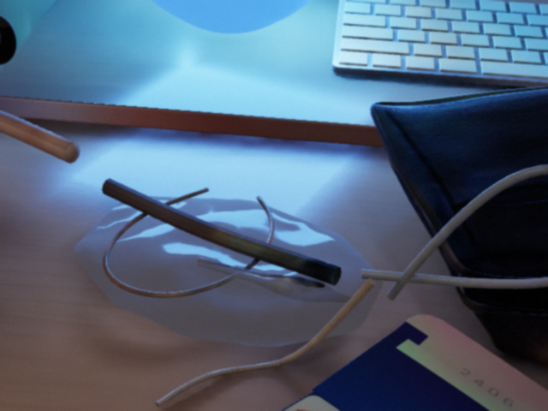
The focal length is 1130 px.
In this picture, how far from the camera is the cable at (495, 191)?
About 0.374 meters
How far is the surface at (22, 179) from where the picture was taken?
About 0.539 meters
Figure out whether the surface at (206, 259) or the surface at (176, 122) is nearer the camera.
The surface at (206, 259)
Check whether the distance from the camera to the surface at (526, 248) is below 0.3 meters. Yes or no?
No
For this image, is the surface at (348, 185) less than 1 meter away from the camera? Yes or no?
Yes
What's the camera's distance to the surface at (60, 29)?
About 0.678 meters
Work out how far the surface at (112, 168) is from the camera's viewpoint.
About 0.553 meters
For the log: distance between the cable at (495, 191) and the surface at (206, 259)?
About 0.139 meters
